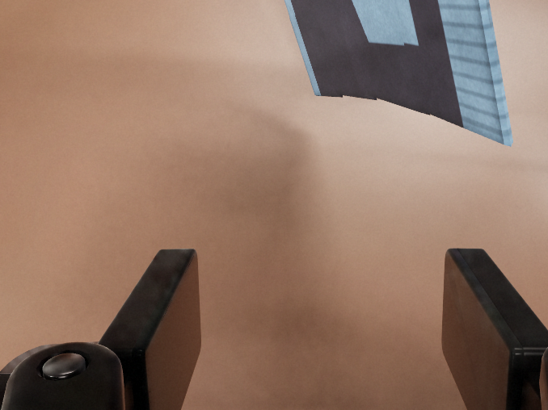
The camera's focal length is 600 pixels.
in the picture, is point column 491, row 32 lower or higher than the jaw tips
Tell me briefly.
Point column 491, row 32 is higher in the picture.
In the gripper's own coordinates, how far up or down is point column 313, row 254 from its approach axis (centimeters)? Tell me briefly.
You'd move 13.8 cm down.
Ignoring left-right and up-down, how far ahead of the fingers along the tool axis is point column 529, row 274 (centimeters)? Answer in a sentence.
In the gripper's forward direction, the gap from the tips to point column 529, row 274 measures 34.5 cm.
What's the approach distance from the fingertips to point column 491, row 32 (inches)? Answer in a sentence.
Counting only the direction the gripper points, point column 491, row 32 is ahead of the jaw tips by 4.6 in.
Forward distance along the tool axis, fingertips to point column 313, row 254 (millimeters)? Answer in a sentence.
In the gripper's forward direction, the gap from the tips to point column 313, row 254 measures 354 mm.
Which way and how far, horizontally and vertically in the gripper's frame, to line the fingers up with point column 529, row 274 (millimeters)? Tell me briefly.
It's 176 mm to the right and 151 mm down.
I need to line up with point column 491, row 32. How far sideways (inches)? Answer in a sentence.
The left-right offset of point column 491, row 32 with respect to the end effector is 2.5 in to the right.
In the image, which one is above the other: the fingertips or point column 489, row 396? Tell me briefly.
In the image, the fingertips are above point column 489, row 396.
